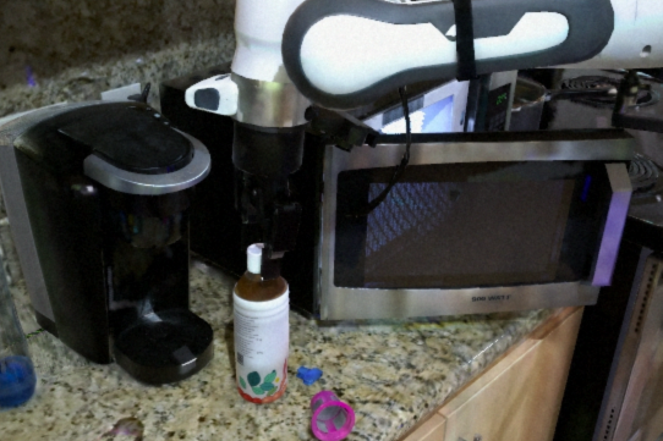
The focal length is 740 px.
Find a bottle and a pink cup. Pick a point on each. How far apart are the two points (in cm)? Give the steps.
Bottle: pixel (262, 312), depth ≈ 85.1 cm
Pink cup: pixel (334, 426), depth ≈ 87.6 cm
Difference in the image plane ≈ 16.3 cm
Depth difference = 87.6 - 85.1 = 2.5 cm
Total distance = √(difference in the image plane² + depth difference²) = √(16.3² + 2.5²) = 16.5 cm
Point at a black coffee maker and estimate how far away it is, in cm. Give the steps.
Pixel: (105, 296)
Edges: (105, 103), (141, 380)
Size in the image = √((141 - 105)² + (380 - 103)²) = 279 px
Real size ≈ 35.3 cm
Distance from the camera = focal length · real size / size in the image = 740 · 35.3 / 279 = 93.6 cm
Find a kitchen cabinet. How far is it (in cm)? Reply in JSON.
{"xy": [536, 376], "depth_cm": 125.0}
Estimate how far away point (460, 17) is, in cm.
57.9
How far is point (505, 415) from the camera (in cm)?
121.5
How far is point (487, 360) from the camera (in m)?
1.01
